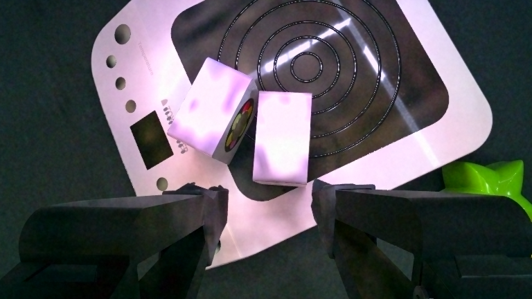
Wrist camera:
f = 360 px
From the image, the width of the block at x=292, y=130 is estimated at 0.8 in.
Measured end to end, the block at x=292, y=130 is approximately 1.5 in.
